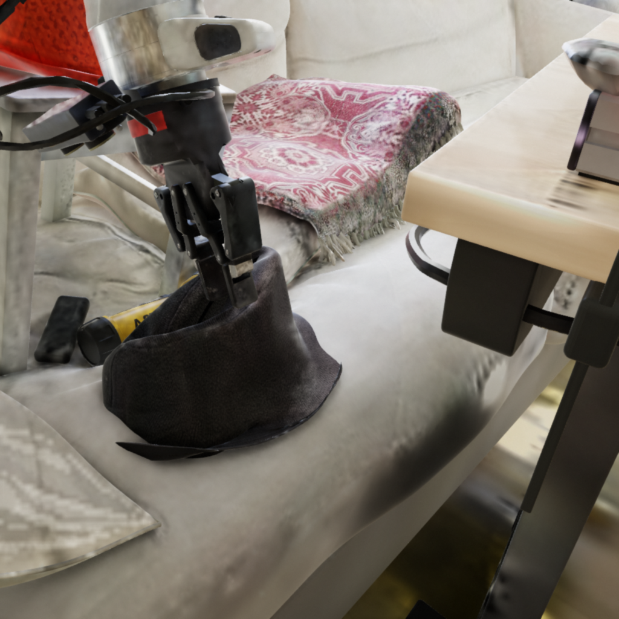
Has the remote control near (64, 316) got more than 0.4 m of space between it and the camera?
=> yes
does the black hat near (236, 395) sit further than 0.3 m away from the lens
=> yes
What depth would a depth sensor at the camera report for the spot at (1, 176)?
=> approximately 0.595 m
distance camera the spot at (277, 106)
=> approximately 1.120 m
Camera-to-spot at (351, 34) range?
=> approximately 1.439 m
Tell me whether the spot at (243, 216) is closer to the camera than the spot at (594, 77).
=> no
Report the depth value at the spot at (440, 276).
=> approximately 0.383 m
